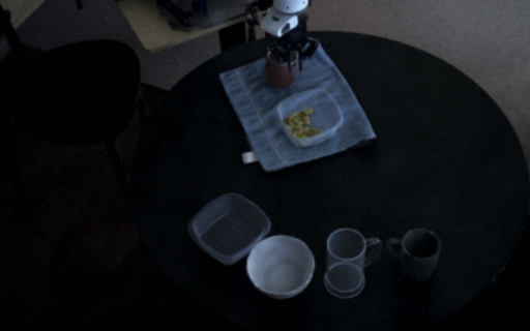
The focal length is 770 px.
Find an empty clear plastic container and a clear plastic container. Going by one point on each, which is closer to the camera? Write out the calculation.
Empty clear plastic container: at (230, 241), depth ≈ 191.6 cm
Clear plastic container: at (330, 111), depth ≈ 213.7 cm
Depths: 191.6 < 213.7
Answer: empty clear plastic container
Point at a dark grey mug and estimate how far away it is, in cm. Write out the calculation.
Pixel: (417, 263)
Edges: (405, 233), (432, 273)
Apparent size = √((432 - 405)² + (273 - 233)²) = 48 px
Real size ≈ 11.4 cm
Distance from the camera = focal length · real size / apparent size = 770 · 11.4 / 48 = 182.9 cm
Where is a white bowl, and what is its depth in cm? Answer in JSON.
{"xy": [266, 265], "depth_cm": 185.2}
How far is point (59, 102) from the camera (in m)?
2.66
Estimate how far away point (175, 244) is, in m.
1.92
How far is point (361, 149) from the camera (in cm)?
209.3
